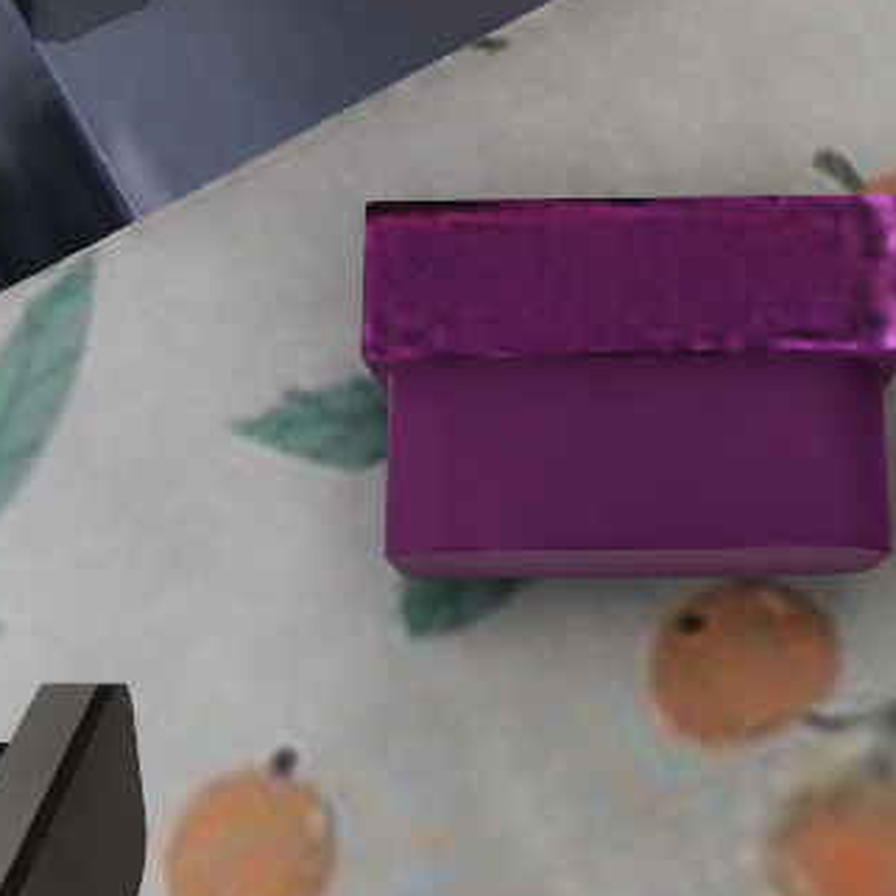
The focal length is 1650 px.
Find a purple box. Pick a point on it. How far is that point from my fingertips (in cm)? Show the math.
Where the fingertips would meet: pixel (607, 726), depth ~ 15.6 cm
Purple box: pixel (679, 461), depth ~ 18.8 cm
Forward = object depth - fingertip depth = 18.8 - 15.6 = 3.2 cm
Right of the fingertips ~ 0.9 cm
Down from the fingertips ~ -2.2 cm
Distance = sqrt(forward**2 + right**2 + down**2) = sqrt(3.2**2 + 0.9**2 + (-2.2)**2) = 4.0 cm
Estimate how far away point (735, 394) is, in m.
0.190
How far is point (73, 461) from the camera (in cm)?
21.9
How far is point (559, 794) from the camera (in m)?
0.200
